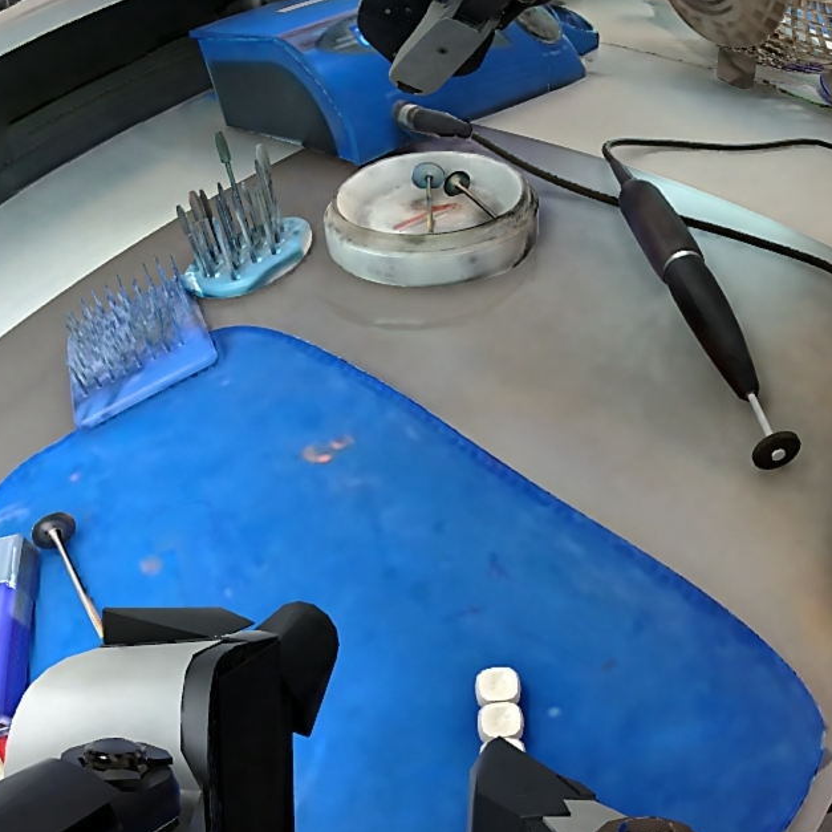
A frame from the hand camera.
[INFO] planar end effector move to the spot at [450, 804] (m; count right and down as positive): [0.014, 0.018]
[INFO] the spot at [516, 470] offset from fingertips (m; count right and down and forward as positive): [0.039, -0.059, 0.083]
